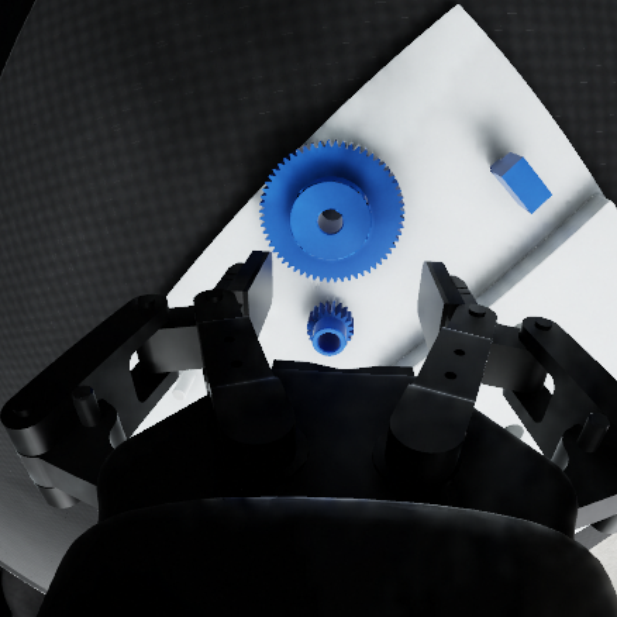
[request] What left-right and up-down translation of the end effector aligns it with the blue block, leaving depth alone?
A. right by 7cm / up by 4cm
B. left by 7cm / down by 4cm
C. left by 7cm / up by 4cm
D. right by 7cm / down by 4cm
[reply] A
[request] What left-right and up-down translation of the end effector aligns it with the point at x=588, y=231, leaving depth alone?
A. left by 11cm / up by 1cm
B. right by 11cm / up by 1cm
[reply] B
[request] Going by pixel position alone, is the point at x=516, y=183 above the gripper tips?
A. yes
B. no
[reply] A
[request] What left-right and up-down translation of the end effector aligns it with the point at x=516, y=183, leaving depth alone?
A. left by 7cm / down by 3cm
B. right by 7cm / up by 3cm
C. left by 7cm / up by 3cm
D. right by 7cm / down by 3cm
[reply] B
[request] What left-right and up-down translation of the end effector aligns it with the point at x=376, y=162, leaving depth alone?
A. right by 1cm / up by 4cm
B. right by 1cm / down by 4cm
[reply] A
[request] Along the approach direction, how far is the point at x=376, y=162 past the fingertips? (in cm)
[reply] 3cm
